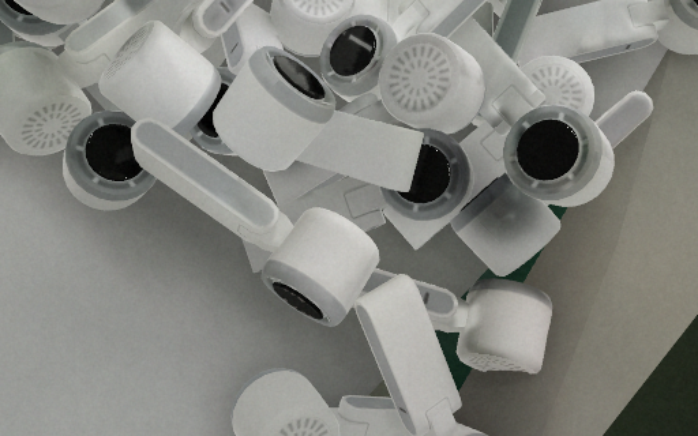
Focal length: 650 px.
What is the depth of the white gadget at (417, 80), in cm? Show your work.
Physical size ≈ 5.6 cm
Edge pixels: (407, 123), (430, 32)
Apparent size = sqrt((430 - 407)^2 + (123 - 32)^2) = 94 px
Distance = focal length * physical size / apparent size = 650 * 5.6 / 94 = 38.7 cm
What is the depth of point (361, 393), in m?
0.457
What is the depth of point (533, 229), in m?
0.420
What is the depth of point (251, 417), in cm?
39.5
